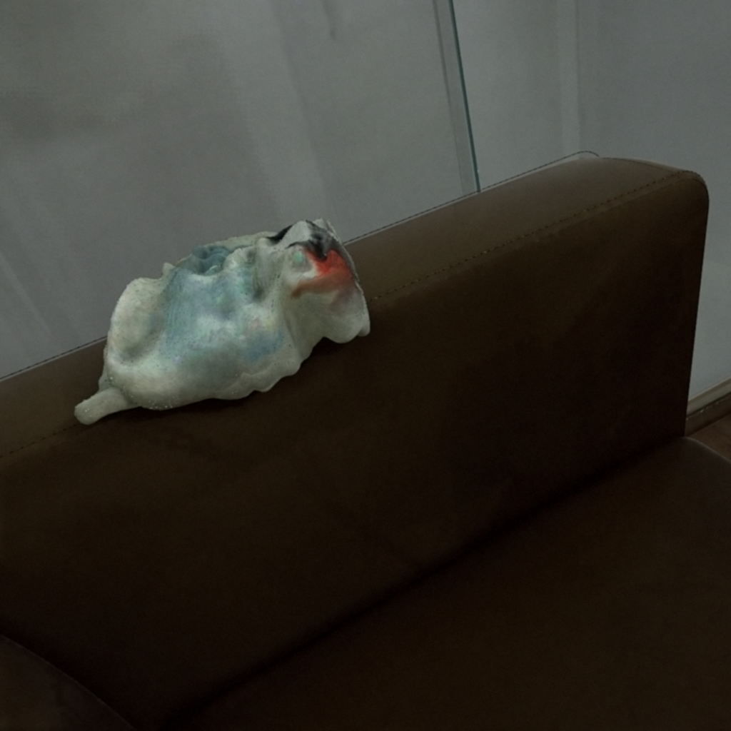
From where the camera stands, is the surface at 612,534 or the surface at 109,668 closer?
Answer:
When the surface at 612,534 and the surface at 109,668 are compared by distance to the camera, the closer is the surface at 109,668.
Which would the camera see as farther away: the surface at 629,218 or the surface at 203,442?
Answer:
In this photo, of the surface at 629,218 and the surface at 203,442, the more distant one is the surface at 629,218.
Please tell me the depth of the surface at 723,480 as seen from the camera.
Answer:
The surface at 723,480 is at a depth of 46.4cm.
Find the distance between the surface at 98,585 and the camera.
Answer:
Looking through the camera, the surface at 98,585 is about 34.7cm away.
